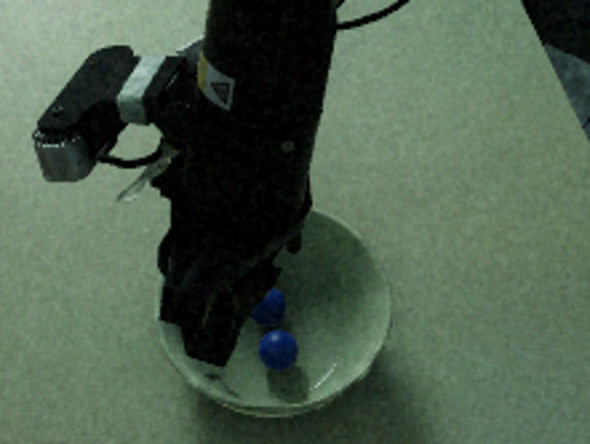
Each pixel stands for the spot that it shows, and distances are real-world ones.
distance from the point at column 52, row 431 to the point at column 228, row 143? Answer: 0.243 m
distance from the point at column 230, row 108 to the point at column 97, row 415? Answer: 0.250 m
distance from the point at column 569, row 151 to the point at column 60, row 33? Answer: 0.332 m
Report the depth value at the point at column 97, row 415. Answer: 0.827 m
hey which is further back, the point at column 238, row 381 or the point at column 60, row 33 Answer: the point at column 60, row 33
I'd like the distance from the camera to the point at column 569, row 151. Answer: 0.922 m
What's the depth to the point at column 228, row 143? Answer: 0.657 m
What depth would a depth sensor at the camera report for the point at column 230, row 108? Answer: 0.647 m
